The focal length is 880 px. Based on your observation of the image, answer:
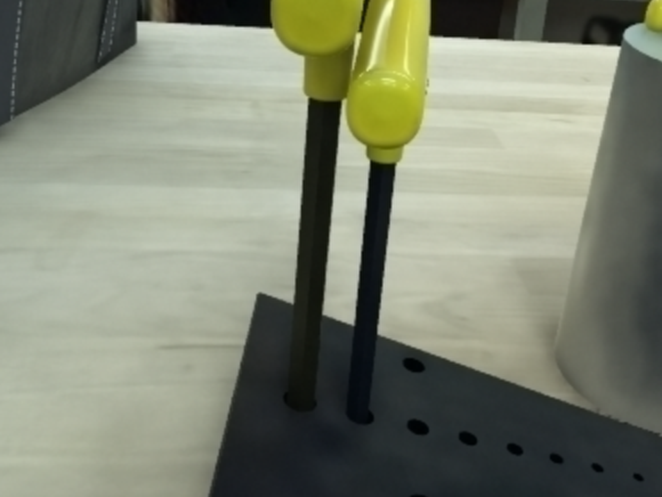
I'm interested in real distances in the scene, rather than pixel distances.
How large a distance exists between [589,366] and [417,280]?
0.12 meters

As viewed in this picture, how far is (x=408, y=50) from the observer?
0.20 meters

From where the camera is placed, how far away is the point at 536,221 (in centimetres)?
55.4

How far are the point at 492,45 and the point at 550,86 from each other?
13.6cm

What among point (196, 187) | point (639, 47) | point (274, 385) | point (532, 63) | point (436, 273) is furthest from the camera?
point (532, 63)

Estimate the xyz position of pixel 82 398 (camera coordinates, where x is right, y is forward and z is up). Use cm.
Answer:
(-10.4, 37.3, -6.3)

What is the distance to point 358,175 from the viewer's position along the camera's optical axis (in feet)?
1.96

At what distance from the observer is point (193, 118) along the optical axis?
26.46 inches

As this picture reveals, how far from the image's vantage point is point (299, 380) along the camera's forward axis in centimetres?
29.9

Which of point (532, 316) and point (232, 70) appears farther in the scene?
point (232, 70)

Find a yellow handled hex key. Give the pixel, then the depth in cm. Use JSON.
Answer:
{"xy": [324, 34], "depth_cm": 18.1}

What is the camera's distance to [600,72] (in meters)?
0.87

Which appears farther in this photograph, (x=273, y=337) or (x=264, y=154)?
(x=264, y=154)

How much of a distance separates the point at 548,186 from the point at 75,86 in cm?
38.7

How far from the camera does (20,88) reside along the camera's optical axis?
2.085 ft

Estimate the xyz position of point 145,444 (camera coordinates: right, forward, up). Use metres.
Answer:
(-0.074, 0.351, -0.077)

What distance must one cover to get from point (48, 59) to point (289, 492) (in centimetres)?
48.0

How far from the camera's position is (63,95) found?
0.70 metres
